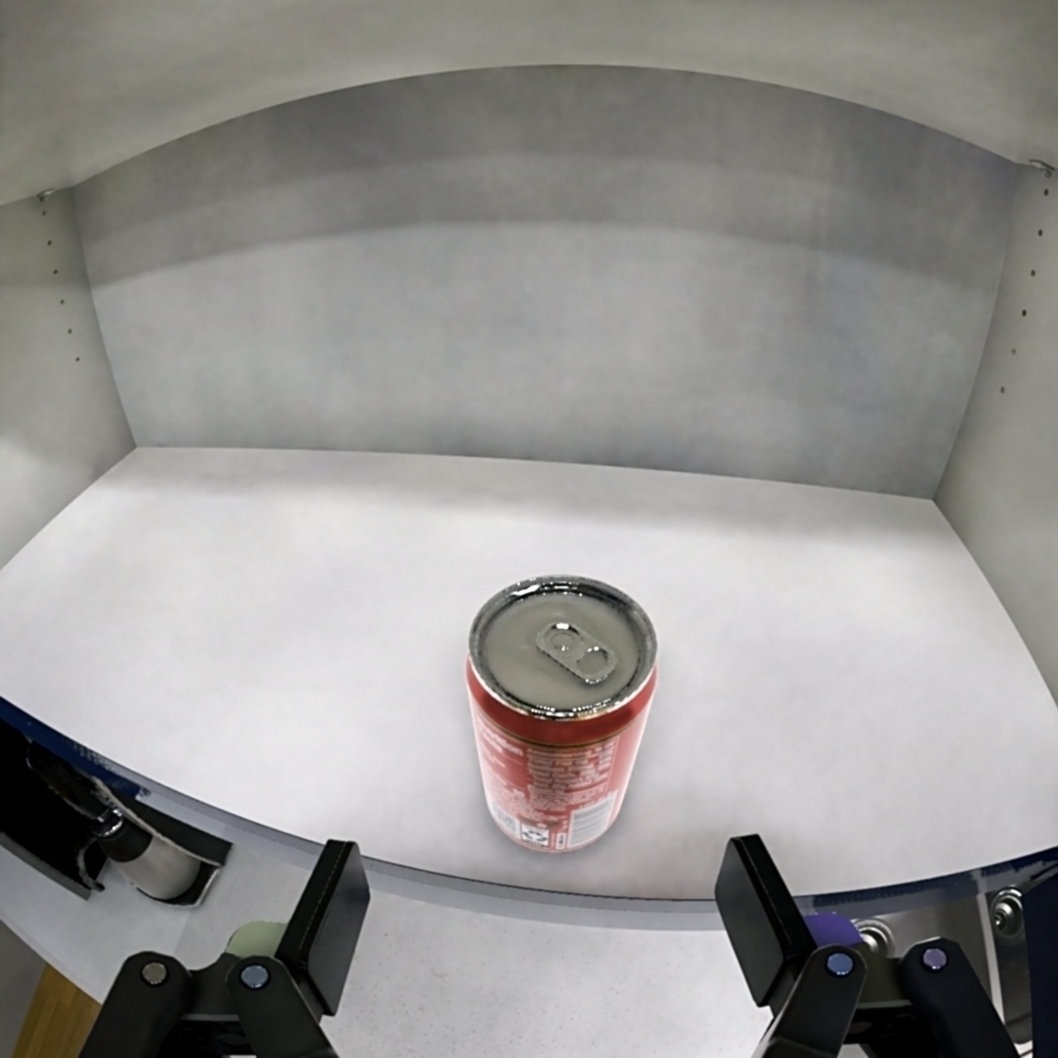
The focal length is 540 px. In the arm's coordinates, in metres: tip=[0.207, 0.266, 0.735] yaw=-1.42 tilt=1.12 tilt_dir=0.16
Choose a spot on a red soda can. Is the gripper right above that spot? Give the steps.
Red soda can: at (525, 668)
Where the gripper would land: (536, 1001)
Offset right in the image ~ -0.005 m
Offset up in the image ~ 0.044 m
Image right, in the arm's axes = (cos(yaw), sin(yaw)) = (cos(-1.42), sin(-1.42)) = (0.150, -0.989)
Image up, in the arm's axes = (-sin(yaw), cos(yaw)) = (0.989, 0.150)
Move = offset right * image right + offset up * image up = -0.005 * (0.150, -0.989) + 0.044 * (0.989, 0.150) = (0.043, 0.012) m
Goal = tip + move = (0.207, 0.266) + (0.043, 0.012) = (0.250, 0.278) m
Length of the move = sqrt(0.043**2 + 0.012**2) = 0.045 m
Lined up (within 0.02 m)? 0.045 >= 0.02, so no
